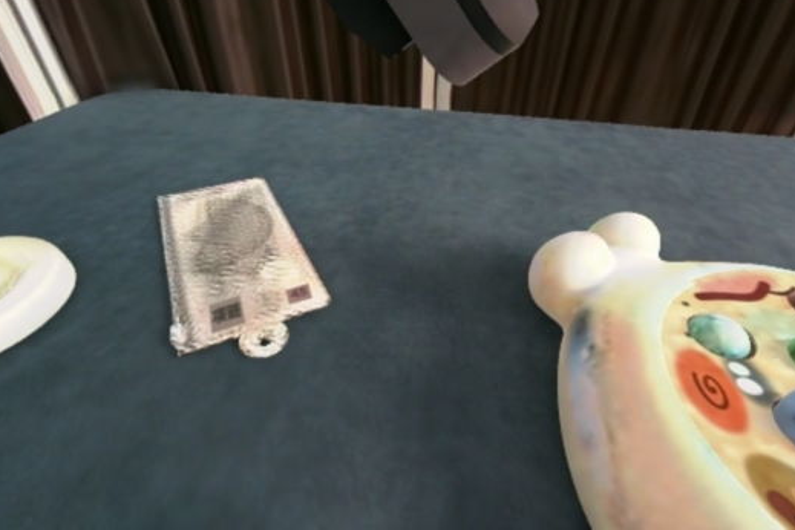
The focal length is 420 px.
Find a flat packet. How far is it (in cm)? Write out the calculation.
Pixel: (207, 258)
Edges: (167, 276), (310, 263)
Apparent span = sqrt((310 - 167)^2 + (276 - 263)^2) = 144 px
Actual span: about 8.8 cm
Distance = focal length * actual span / apparent span = 420 * 8.8 / 144 = 25.7 cm
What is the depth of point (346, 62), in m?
0.608
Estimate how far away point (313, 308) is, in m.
0.242
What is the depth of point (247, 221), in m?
0.311
